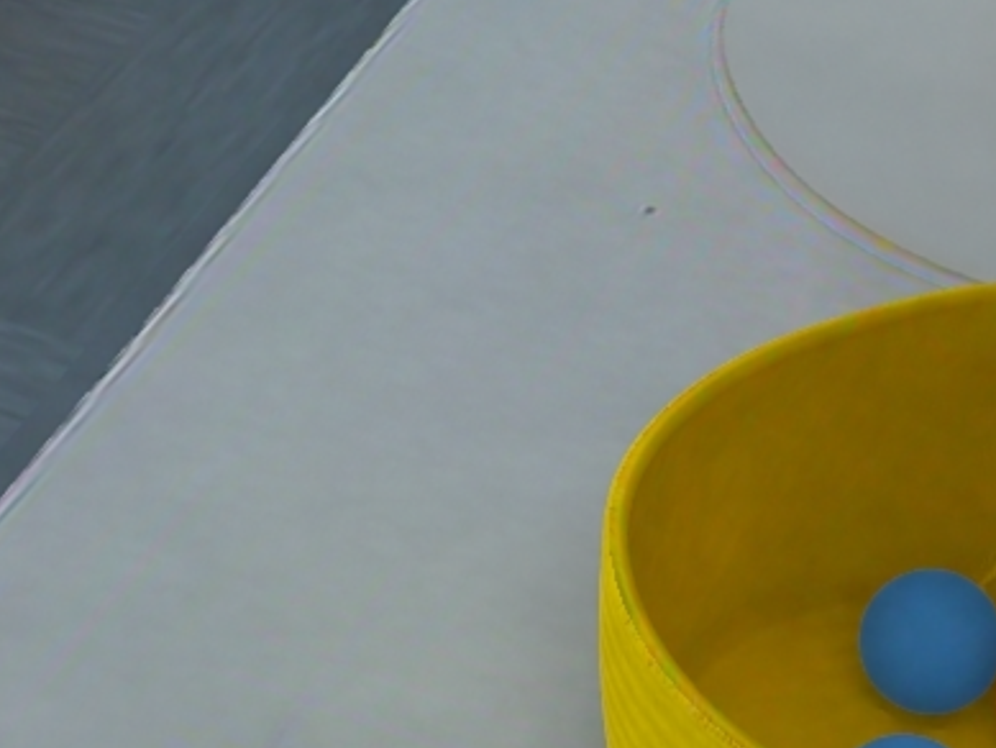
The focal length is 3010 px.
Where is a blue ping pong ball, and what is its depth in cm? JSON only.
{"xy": [958, 654], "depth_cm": 80.2}
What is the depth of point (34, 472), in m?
0.88
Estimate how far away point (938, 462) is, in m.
0.84
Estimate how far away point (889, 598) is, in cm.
81.2
